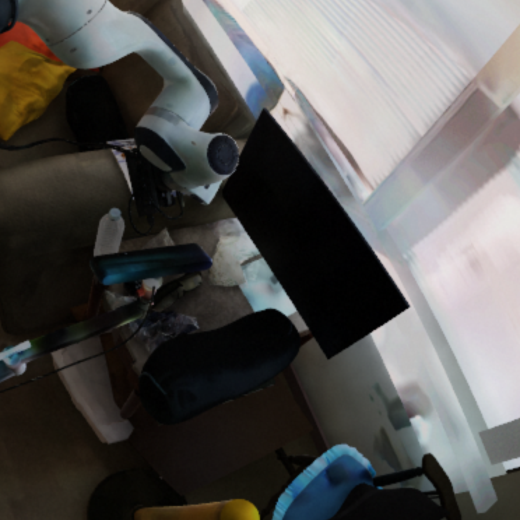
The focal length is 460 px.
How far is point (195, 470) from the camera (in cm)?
141.6
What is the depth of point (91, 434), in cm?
158.8
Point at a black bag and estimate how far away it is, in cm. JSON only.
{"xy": [185, 392], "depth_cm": 94.0}
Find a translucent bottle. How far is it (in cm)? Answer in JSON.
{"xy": [109, 232], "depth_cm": 108.5}
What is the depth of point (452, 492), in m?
1.093
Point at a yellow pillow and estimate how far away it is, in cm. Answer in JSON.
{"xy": [18, 85], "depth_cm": 142.2}
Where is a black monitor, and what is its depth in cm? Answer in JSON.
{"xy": [305, 267], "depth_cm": 112.4}
